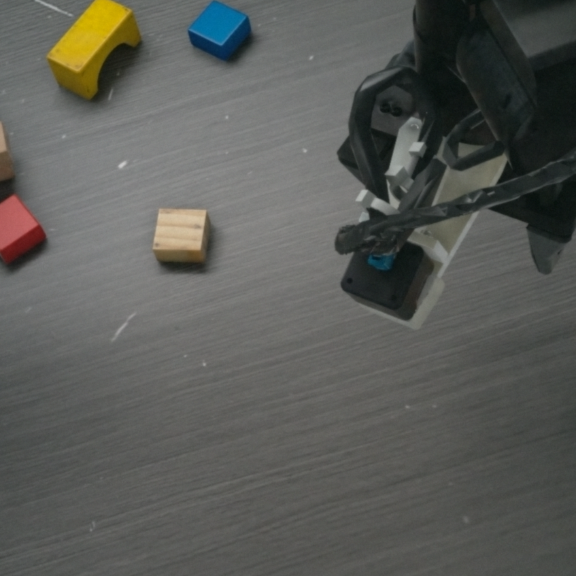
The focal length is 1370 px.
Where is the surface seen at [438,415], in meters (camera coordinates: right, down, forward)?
(0.083, 0.071, 0.755)

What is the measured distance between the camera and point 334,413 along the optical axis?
764mm

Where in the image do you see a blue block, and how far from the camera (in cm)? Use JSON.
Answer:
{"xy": [227, 27], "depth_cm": 89.3}

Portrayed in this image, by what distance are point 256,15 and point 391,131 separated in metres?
0.298

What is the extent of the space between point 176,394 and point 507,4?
0.349 meters

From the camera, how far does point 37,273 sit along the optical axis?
32.92 inches

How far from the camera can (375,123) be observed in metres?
0.650

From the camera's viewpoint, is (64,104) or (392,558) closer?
(392,558)

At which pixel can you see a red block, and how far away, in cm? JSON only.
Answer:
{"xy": [19, 227], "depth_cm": 83.6}

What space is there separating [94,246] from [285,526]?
0.221 metres

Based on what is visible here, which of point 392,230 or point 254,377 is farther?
point 254,377

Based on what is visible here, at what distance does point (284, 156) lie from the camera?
0.856 m

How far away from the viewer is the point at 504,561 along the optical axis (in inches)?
27.95

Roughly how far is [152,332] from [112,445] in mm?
74

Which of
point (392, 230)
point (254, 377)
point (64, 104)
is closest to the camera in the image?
point (392, 230)

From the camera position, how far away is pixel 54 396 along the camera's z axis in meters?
0.793

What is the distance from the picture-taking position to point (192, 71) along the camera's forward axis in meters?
0.899

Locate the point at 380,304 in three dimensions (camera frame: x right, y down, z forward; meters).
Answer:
(0.041, 0.007, 0.599)

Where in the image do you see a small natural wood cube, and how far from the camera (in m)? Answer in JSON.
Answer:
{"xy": [192, 240], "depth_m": 0.817}

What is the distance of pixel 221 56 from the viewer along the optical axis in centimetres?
89.6

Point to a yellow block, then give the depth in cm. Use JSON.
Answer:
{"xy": [96, 38], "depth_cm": 88.5}
